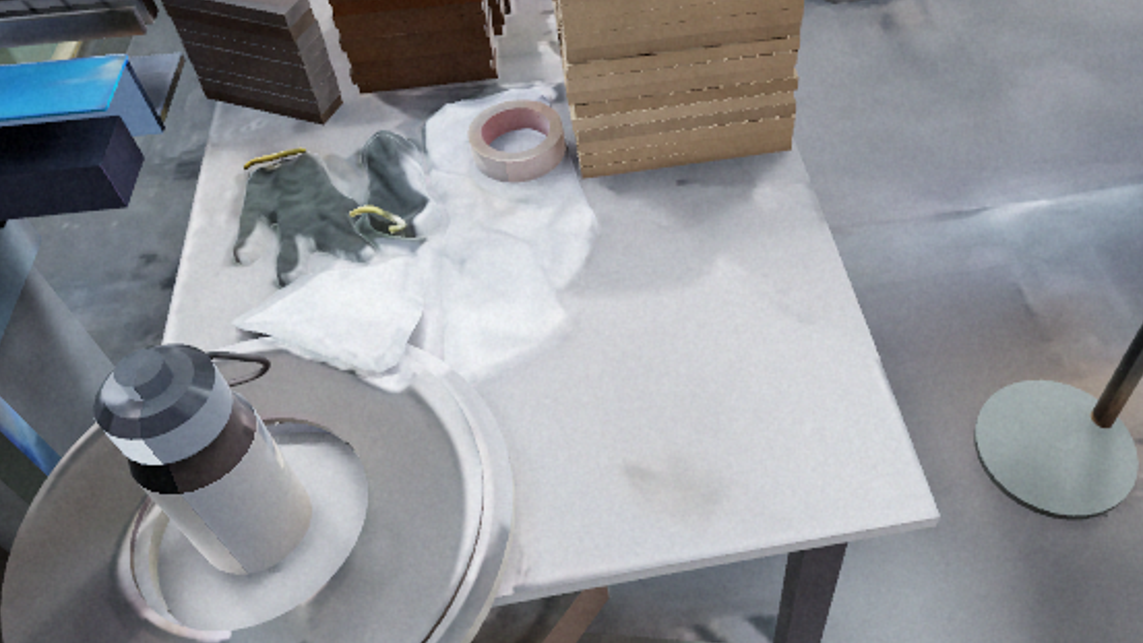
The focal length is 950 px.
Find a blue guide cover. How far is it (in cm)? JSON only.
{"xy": [58, 94], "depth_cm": 103.9}
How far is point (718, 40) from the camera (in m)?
1.00
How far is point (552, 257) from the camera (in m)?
1.02
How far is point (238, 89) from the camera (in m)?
1.18
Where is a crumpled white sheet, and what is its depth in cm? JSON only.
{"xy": [509, 282], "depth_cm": 99.8}
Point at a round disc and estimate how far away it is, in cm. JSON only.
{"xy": [67, 586], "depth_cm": 77.1}
